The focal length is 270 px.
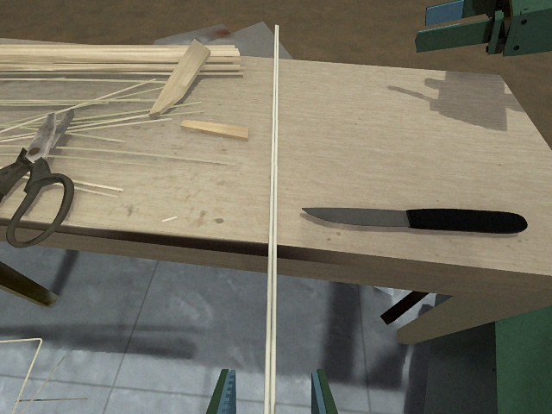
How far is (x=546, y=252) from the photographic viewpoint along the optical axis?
0.250m

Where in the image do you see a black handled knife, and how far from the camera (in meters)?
(469, 217), 0.252 meters

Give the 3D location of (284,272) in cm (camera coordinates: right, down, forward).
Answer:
(1.0, 7.8, 31.5)

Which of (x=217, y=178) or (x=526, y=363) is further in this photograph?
(x=526, y=363)

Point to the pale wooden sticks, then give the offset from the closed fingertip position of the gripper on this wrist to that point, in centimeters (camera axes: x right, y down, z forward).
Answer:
(13,53), offset (-39.3, -32.7, 26.0)

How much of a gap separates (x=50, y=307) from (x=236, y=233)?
0.648 meters

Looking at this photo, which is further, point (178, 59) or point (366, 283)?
point (178, 59)

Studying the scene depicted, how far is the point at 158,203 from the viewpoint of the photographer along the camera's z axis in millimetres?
275

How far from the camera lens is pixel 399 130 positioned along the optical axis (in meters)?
0.348

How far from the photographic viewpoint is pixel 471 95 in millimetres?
397

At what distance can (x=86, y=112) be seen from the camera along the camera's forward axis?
36.0 cm

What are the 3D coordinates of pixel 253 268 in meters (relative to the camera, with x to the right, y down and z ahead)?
(-0.027, 0.073, 0.316)

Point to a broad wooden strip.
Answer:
[187,65]

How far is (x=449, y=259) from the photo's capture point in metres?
0.244

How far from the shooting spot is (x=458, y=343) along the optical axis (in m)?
0.451

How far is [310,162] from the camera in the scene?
1.025ft

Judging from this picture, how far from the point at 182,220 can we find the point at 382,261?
0.648 feet

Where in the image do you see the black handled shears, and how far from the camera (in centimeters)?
[39,177], 27.2 centimeters

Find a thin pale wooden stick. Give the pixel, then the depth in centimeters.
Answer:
[267,331], 20.4 centimeters

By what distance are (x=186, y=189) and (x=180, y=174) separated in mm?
24

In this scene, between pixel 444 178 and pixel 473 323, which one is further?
pixel 473 323

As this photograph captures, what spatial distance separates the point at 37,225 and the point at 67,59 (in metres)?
0.286
